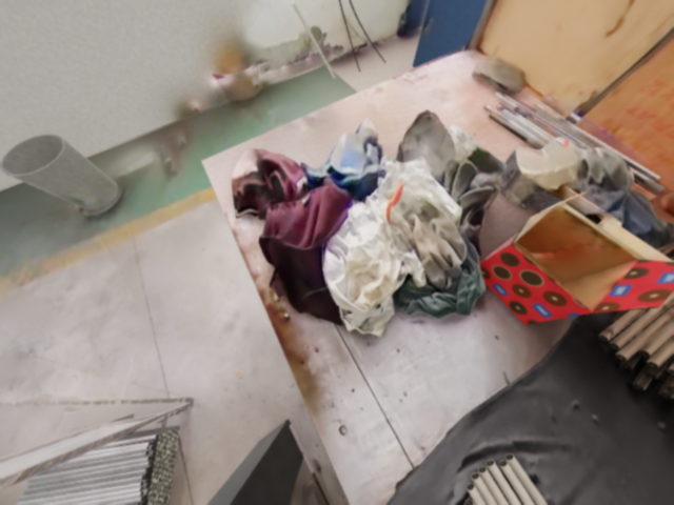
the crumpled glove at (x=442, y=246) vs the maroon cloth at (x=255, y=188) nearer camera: The crumpled glove
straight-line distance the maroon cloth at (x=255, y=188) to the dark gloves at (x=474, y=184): 461 mm
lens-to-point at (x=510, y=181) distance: 503 mm
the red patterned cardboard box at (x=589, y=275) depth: 382 mm
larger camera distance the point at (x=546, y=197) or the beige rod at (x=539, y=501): The point at (x=546, y=197)
